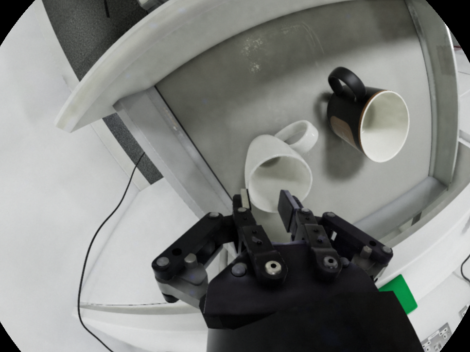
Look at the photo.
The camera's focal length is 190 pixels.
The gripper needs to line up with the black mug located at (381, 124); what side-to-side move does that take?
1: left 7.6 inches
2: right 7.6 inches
2: right 7.6 inches

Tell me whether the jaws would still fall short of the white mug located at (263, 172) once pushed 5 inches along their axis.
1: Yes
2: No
2: No

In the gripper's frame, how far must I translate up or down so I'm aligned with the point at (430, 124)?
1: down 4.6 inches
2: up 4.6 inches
2: up 4.6 inches

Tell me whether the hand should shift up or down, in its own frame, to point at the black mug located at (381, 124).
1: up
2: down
1: up

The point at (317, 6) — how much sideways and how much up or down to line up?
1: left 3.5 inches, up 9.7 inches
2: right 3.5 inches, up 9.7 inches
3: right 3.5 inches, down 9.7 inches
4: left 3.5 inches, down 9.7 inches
2: right 3.5 inches, up 9.7 inches

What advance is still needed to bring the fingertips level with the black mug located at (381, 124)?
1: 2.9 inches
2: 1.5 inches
1: 2.9 inches

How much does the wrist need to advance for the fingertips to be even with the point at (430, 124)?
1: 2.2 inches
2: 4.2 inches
2: 4.2 inches

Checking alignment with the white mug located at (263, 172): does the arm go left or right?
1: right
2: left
1: right

